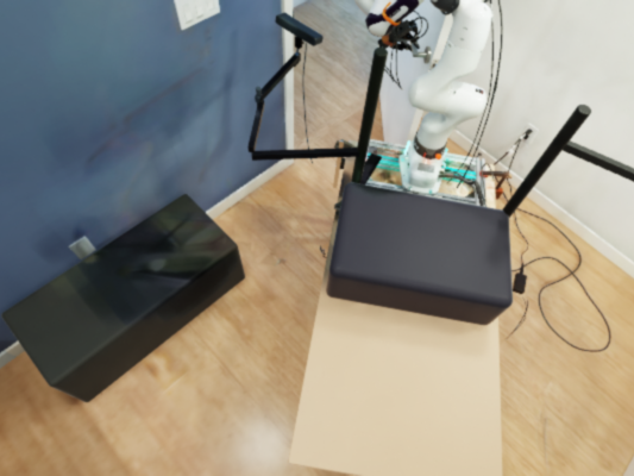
What distance separates the black case near (x=161, y=252) from the camera (cm)? Reply in plain English. Answer: The z-distance from the camera to the black case near (x=161, y=252) is 200 cm.
Depth to the spot at (x=311, y=406), please. Use cm. Reply in plain English. Answer: The distance between the lens and the spot at (x=311, y=406) is 134 cm.
What's the distance from my viewpoint to the spot at (x=199, y=412) (cm)? Reply in plain English. Answer: The spot at (x=199, y=412) appears at a camera distance of 201 cm.
How much distance separates the camera from the spot at (x=281, y=275) (cm)? Reply in plain English. Answer: Along the camera's viewing axis, the spot at (x=281, y=275) is 234 cm out.
What's the z-distance of the spot at (x=619, y=327) from the camera (cm)? Reply in plain English. Answer: The depth of the spot at (x=619, y=327) is 227 cm.
